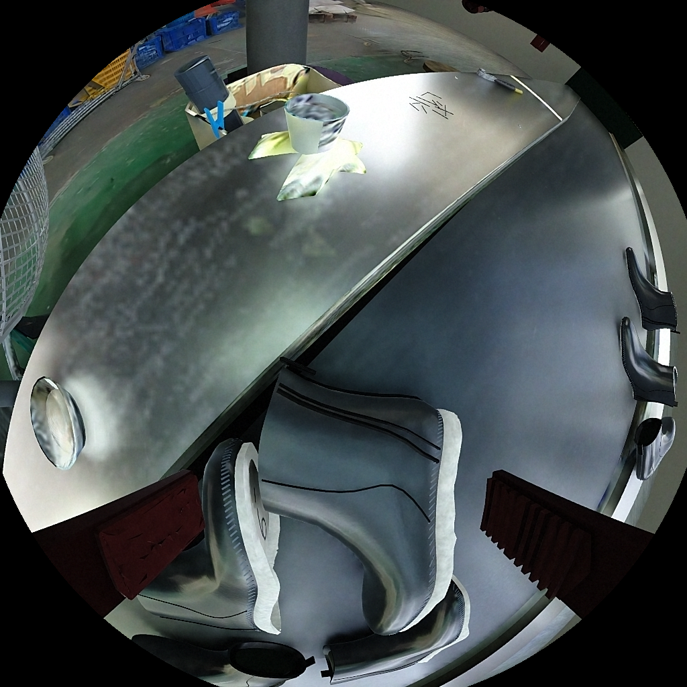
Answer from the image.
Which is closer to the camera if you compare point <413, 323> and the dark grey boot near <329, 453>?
dark grey boot near <329, 453>

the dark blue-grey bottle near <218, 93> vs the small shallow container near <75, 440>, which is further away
dark blue-grey bottle

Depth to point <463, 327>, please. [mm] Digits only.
230

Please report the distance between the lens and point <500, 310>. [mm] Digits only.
241

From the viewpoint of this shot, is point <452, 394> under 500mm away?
Yep.

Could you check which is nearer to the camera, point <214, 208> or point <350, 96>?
point <214, 208>

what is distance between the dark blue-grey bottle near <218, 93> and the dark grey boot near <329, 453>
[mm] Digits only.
480

